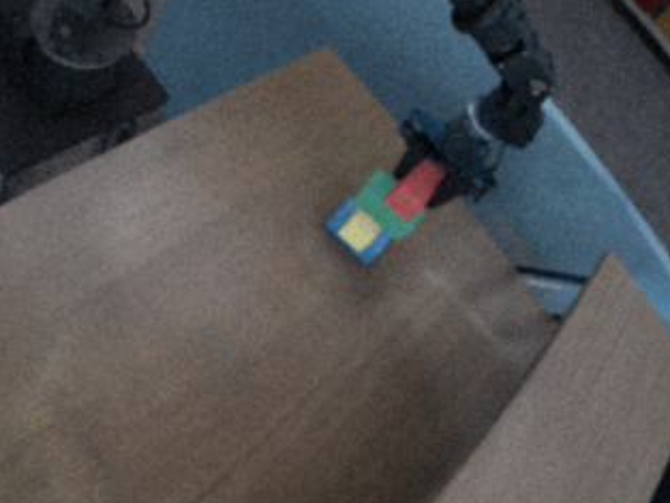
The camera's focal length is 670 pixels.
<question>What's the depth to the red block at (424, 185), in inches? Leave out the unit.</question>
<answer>23.7</answer>
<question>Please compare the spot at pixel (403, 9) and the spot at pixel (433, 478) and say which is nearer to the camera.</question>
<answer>spot at pixel (433, 478)</answer>
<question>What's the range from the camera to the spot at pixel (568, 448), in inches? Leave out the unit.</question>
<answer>22.2</answer>
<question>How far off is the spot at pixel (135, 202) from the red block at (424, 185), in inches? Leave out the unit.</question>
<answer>10.6</answer>
